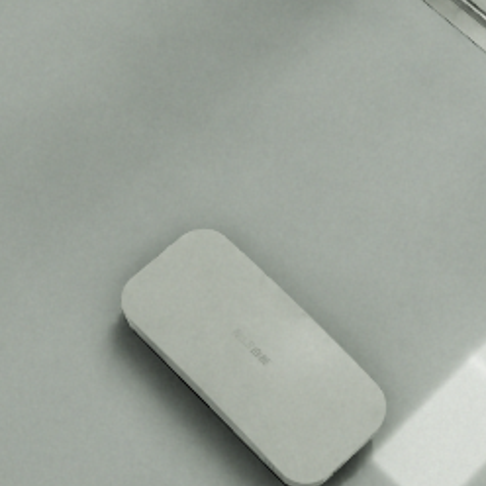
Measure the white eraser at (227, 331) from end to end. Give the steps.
Real size ≈ 12.9 cm
Edges: (154, 258), (352, 456)
Apparent size = √((352 − 154)² + (456 − 258)²) = 280 px
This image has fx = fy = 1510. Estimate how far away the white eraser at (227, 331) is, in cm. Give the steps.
Distance from the camera = focal length × real size ÷ apparent size = 1510 × 12.9 ÷ 280 = 69.6 cm
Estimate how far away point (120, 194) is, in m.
0.732
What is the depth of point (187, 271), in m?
0.689
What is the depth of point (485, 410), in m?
0.699
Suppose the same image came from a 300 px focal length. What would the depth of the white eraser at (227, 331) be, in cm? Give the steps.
Distance from the camera = focal length × real size ÷ apparent size = 300 × 12.9 ÷ 280 = 13.8 cm
